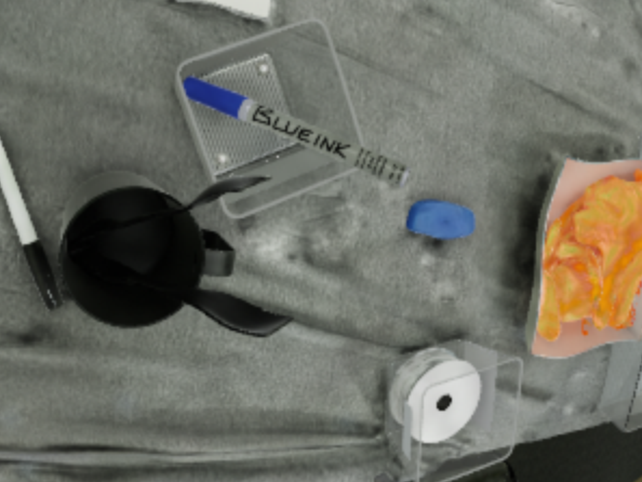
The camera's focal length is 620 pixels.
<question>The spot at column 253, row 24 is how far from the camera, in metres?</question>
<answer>Approx. 0.432 metres</answer>
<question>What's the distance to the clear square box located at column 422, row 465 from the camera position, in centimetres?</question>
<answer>Approx. 51.6 centimetres</answer>
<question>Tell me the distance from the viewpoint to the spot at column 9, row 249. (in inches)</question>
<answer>Approx. 15.6 inches</answer>
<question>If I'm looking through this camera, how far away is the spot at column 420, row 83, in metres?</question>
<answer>Approx. 0.496 metres</answer>
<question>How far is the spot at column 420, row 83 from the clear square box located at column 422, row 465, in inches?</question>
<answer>Approx. 12.7 inches</answer>
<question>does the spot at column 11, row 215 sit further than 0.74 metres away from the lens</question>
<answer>No</answer>
